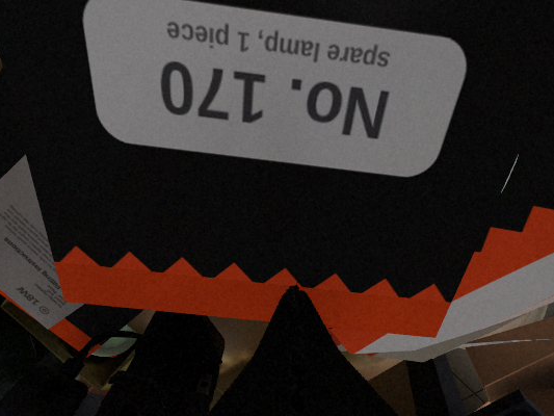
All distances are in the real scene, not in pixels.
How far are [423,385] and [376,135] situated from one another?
0.413m

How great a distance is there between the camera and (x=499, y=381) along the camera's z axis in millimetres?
686

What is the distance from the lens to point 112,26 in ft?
0.339

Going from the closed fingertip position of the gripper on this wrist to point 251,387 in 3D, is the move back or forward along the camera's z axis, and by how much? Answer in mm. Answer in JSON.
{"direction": "back", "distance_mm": 46}

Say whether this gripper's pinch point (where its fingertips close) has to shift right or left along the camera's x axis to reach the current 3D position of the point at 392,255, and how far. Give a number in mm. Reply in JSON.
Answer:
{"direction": "right", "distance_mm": 44}

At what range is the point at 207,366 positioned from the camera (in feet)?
0.897

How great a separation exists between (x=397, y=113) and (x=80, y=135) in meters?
0.113

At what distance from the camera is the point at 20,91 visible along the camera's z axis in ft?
0.375

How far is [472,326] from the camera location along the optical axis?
0.714 ft

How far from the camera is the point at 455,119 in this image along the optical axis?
0.356ft

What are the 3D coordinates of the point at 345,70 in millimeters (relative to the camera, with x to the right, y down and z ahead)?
(23, -45, 104)

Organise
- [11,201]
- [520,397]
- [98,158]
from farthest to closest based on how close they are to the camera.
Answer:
[520,397], [11,201], [98,158]

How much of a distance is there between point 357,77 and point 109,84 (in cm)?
8.3

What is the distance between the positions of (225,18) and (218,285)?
0.106 m

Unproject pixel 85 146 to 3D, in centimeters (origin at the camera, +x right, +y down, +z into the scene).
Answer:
(-7.0, -2.3, 12.2)

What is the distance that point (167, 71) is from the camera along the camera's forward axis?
0.108m

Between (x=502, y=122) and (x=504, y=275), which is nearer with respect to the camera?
(x=502, y=122)

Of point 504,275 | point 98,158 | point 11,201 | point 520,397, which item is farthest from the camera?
point 520,397

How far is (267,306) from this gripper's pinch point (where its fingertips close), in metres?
0.057

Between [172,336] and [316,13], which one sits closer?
[316,13]

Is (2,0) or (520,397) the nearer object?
(2,0)

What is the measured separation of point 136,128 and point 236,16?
0.169ft

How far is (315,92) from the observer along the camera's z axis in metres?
0.108

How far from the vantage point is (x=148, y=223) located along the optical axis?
13.5 cm

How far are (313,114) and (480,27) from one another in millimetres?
58

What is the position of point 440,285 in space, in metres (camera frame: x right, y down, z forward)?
(0.074, 0.035, 0.141)

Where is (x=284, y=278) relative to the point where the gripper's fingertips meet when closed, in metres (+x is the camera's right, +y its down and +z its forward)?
(-0.002, 0.002, 0.045)
